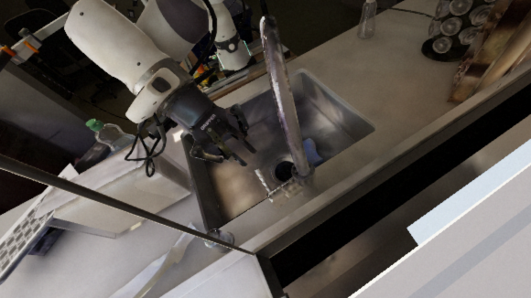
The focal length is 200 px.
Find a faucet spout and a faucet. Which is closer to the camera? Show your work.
Faucet spout: at (301, 166), depth ≈ 39.0 cm
Faucet: at (298, 183), depth ≈ 43.9 cm
Compare the depths: 39.0 < 43.9
Answer: faucet spout
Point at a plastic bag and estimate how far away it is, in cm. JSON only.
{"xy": [131, 294], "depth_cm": 42.2}
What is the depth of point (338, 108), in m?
0.727
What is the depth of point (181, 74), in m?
0.326
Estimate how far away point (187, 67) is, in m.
1.105
